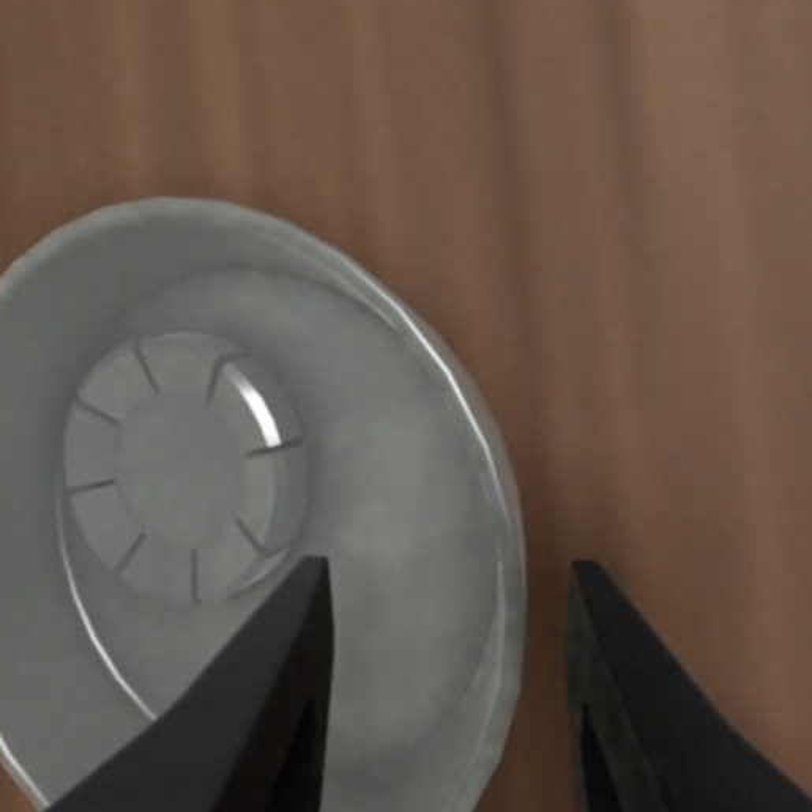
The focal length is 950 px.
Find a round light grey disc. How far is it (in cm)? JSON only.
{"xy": [193, 415], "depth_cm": 14.3}
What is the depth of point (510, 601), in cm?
10.9
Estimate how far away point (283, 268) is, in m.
0.14
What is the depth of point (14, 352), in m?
0.15
